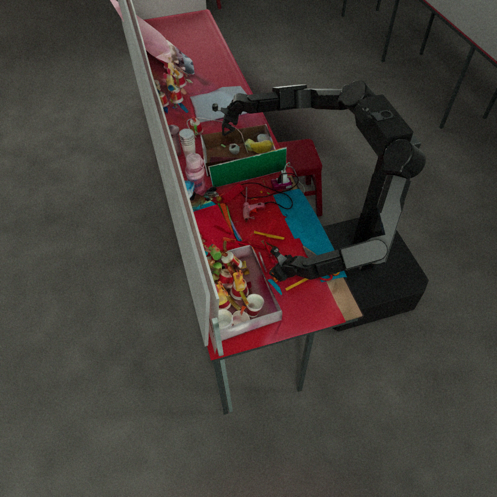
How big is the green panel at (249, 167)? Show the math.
True size ~ 40.1 cm
Endpoints: (210, 177), (286, 158)
Size in pixels = sqrt((286 - 210)**2 + (177 - 158)**2) = 78 px
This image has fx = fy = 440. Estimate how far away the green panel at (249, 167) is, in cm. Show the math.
Depth = focal length * true size / size in pixels = 440 * 40.1 / 78 = 226.2 cm
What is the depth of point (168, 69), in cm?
256.9
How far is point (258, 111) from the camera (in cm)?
211.4
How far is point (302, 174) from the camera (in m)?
2.81
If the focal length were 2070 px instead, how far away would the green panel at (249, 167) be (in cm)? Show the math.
Depth = focal length * true size / size in pixels = 2070 * 40.1 / 78 = 1064.2 cm
